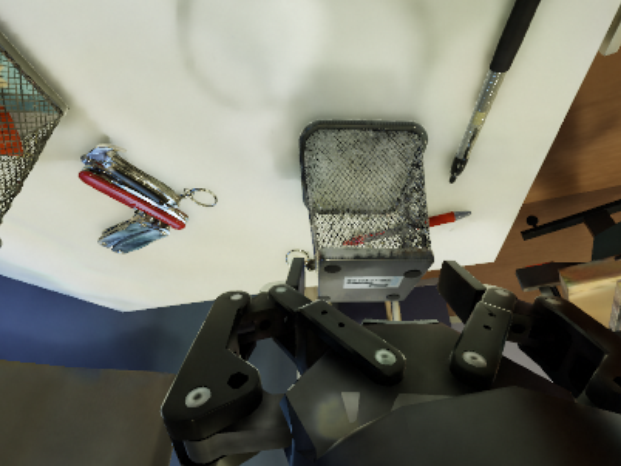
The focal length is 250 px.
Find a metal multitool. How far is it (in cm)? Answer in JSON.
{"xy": [130, 229], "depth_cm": 27.1}
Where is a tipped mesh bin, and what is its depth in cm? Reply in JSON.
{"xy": [396, 266], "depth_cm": 14.7}
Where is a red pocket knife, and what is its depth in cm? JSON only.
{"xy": [98, 170], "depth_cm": 21.1}
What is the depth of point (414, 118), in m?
0.181
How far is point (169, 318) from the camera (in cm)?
68.6
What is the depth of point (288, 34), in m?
0.140
